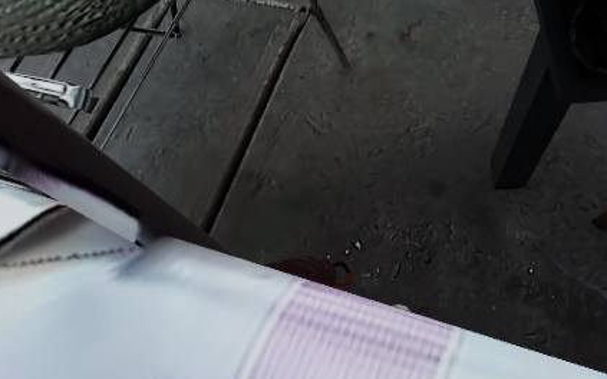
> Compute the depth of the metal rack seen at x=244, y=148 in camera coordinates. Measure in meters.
about 0.806 m
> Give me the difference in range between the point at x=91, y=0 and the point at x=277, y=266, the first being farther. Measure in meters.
about 0.261 m
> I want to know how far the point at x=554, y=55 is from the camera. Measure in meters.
about 0.500 m
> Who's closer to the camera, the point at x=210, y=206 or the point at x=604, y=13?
the point at x=604, y=13
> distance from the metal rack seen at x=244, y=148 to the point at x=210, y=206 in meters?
about 0.103 m
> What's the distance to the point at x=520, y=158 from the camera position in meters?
about 0.770 m
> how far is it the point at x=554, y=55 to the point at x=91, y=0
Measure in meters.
about 0.462 m
